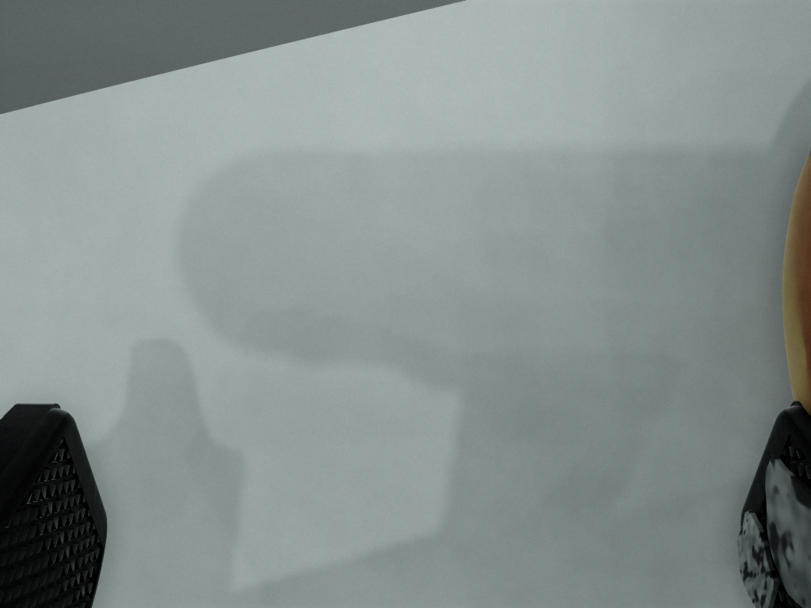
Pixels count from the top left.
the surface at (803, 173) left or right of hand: right
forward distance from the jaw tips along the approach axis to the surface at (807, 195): 1.2 cm
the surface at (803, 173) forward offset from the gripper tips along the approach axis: 1.7 cm
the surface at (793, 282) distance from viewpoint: 8.9 cm
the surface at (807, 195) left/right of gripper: right
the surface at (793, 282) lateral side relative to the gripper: right
